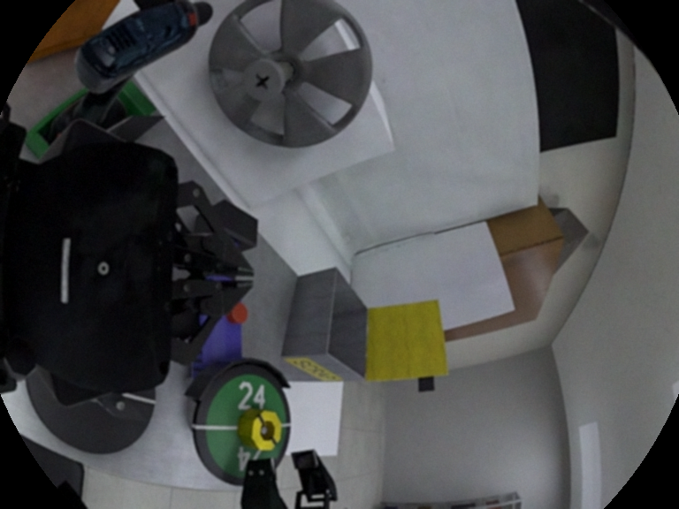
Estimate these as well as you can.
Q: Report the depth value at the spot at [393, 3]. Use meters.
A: ~0.479 meters
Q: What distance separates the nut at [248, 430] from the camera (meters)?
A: ~0.187 meters
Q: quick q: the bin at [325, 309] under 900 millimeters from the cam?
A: yes
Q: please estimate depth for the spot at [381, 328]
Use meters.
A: ~0.586 meters
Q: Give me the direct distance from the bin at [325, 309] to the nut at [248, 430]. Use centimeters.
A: ~28.5 centimeters
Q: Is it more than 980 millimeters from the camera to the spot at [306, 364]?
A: no
